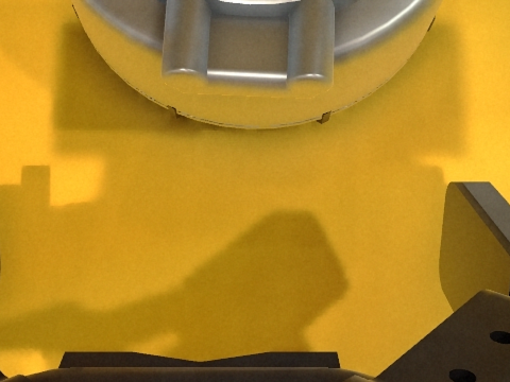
Is moving up or moving down in the wrist cam view what aims the gripper at the spot at pixel (x=191, y=4)? Reply in plain English.

Up in the wrist-cam view.

Quick one: lateral offset from the jaws to the spot at pixel (x=369, y=113)? Reply in plain English.

1.4 in to the right or so.

State the up/down offset of the spot at pixel (x=369, y=113) from the gripper's pointing line in the gripper's frame. Reply in plain English.

Move 0.4 in up.

Horizontal alignment with the spot at pixel (x=48, y=151) requires moving which way, left or right? Reply in plain English.

From what I can see, left.

Need depth of the spot at pixel (x=191, y=4) from the camera. Reply in plain English.

Maybe 5.8 in.

My hand camera: how far up or down to the spot at pixel (x=48, y=151) from my aim? Reply in plain English.

Jog 0.1 in up.

How deep is the spot at pixel (x=48, y=151) relative to the fingertips, in the gripper's pointing direction? Reply in plain English.

Roughly 1.4 in.

